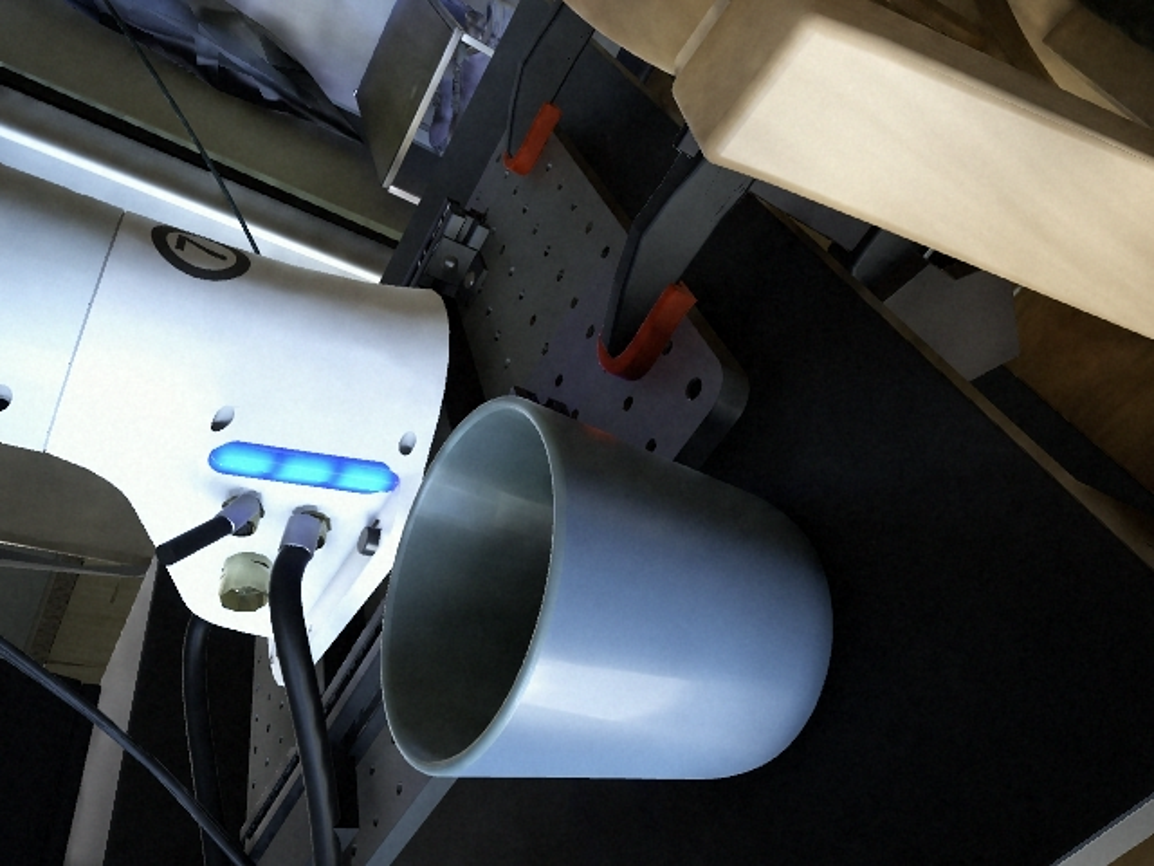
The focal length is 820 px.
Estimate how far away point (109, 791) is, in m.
0.554
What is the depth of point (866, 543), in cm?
20.7
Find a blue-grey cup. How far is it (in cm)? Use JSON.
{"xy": [604, 663], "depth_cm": 16.5}
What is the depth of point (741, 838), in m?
0.213
